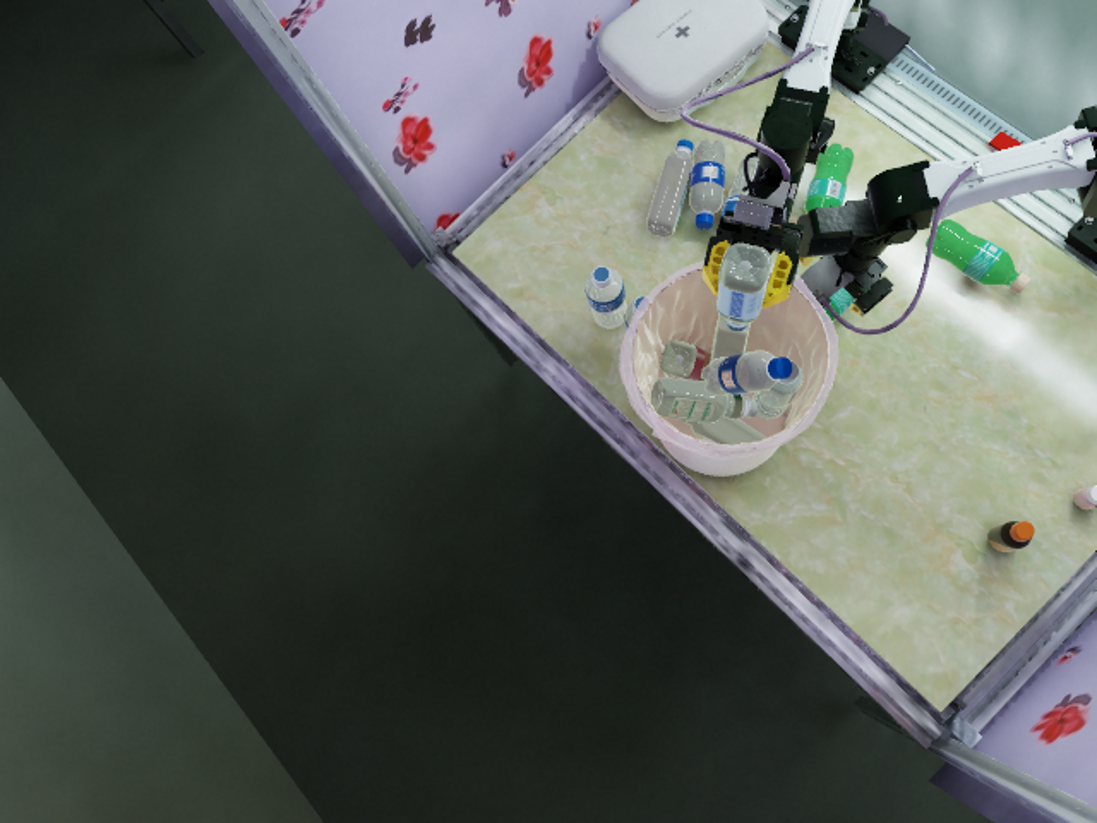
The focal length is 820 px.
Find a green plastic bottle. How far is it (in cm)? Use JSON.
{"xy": [967, 259], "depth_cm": 131.1}
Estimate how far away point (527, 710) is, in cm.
202.3
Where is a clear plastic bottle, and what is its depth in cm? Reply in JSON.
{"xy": [660, 220], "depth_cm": 141.3}
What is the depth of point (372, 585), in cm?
216.7
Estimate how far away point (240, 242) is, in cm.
250.8
